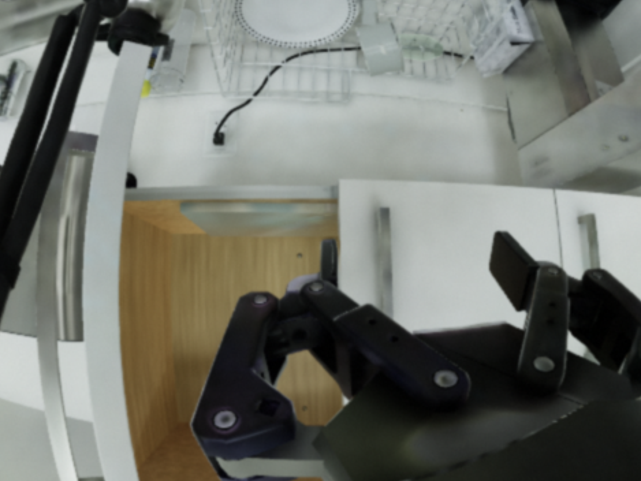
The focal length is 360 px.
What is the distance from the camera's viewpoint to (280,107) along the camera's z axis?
2.641ft

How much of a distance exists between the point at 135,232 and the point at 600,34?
3.244 ft

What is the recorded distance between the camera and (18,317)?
507 mm

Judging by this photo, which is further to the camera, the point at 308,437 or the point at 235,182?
the point at 235,182

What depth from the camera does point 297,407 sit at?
712mm

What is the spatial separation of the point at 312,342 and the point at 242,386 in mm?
43

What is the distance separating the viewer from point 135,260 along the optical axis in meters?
0.556

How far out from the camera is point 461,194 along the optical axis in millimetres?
463

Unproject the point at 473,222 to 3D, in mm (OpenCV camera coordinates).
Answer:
(208, -25, 459)

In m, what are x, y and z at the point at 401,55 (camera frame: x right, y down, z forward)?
(0.169, -0.403, 0.695)

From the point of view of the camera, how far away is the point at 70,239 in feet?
1.796

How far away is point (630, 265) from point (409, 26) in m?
0.718

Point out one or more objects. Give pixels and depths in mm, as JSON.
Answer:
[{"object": "flat pale container", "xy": [280, 224], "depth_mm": 578}, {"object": "plate", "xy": [330, 10], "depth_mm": 654}]

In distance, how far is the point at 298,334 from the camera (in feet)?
0.386

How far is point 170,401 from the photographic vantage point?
65.6 centimetres

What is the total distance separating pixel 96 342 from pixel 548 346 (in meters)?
0.183

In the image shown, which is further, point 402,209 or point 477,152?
point 477,152

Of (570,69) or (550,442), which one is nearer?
(550,442)
